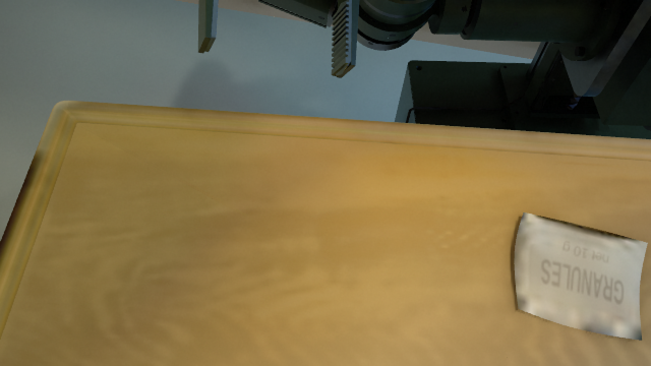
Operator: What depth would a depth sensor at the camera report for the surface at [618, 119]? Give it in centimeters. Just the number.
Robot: 60.8
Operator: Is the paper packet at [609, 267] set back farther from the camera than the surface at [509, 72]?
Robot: No.
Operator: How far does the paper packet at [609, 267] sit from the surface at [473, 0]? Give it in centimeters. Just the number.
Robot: 28.6
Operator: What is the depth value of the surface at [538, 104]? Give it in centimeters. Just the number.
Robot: 95.6
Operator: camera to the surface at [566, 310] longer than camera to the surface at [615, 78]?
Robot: No.
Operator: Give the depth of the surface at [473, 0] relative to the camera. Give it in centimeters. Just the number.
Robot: 53.4
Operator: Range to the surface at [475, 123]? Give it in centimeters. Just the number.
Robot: 101.7
